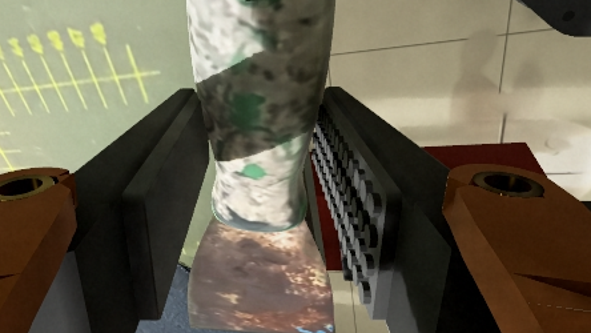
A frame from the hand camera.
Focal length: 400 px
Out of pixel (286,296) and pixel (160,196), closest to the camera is pixel (160,196).
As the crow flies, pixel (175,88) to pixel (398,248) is 12.1 cm.
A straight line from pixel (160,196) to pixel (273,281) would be 11.8 cm long.
